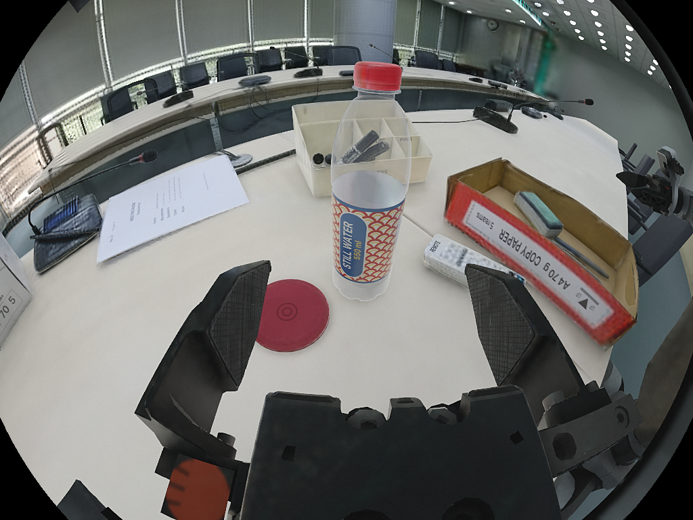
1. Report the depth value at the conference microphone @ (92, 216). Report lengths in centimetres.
34.4
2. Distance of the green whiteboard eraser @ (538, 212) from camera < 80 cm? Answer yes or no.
Yes.
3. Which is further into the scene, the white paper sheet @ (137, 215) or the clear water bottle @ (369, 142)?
white paper sheet
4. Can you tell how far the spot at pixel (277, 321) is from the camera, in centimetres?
25.7
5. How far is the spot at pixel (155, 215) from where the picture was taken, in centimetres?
36.6
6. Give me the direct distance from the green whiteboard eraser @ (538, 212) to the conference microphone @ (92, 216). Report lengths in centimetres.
84.6
